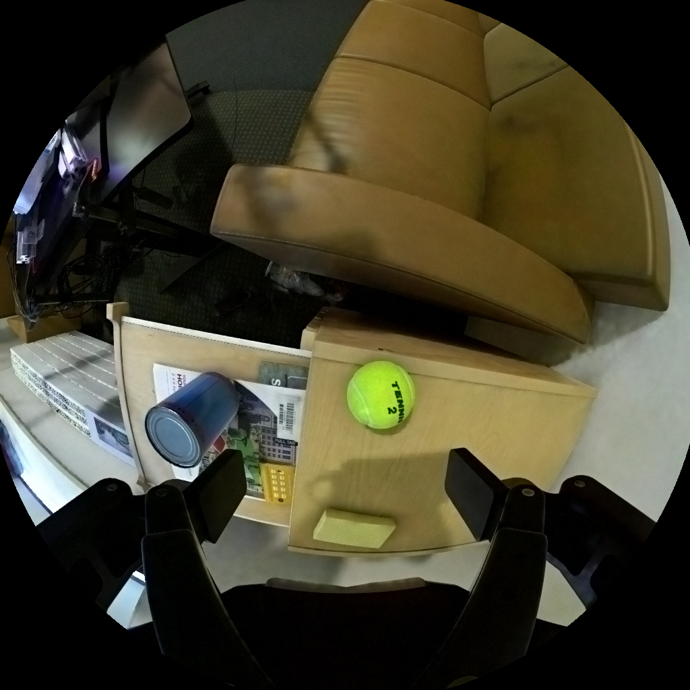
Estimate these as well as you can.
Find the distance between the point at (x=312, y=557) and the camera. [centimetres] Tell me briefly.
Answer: Roughly 39.5 cm from the viewpoint.
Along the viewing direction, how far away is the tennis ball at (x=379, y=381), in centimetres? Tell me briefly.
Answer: The camera is 21.0 cm from the tennis ball at (x=379, y=381).
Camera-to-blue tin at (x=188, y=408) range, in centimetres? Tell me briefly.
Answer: Close to 20.1 cm.
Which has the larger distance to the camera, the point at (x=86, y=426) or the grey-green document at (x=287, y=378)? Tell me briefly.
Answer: It would be the point at (x=86, y=426).
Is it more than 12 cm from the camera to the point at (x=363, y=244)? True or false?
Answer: True
